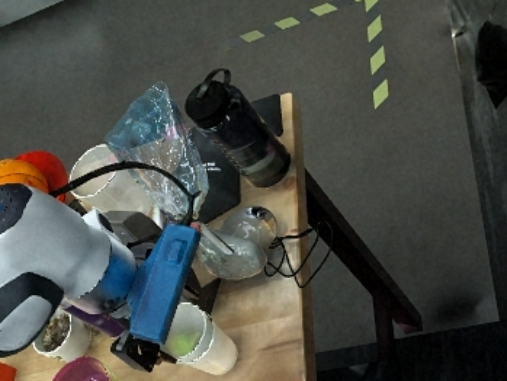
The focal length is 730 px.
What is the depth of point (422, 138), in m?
2.28
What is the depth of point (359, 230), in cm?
223.8
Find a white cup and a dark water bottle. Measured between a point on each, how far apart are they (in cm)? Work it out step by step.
White cup: at (217, 355), depth ≈ 99.5 cm
Dark water bottle: at (244, 149), depth ≈ 105.7 cm
Difference in the image plane ≈ 29.2 cm
Depth difference = 105.7 - 99.5 = 6.2 cm
Distance = sqrt(difference in the image plane^2 + depth difference^2) = sqrt(29.2^2 + 6.2^2) = 29.9 cm
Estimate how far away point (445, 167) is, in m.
2.20
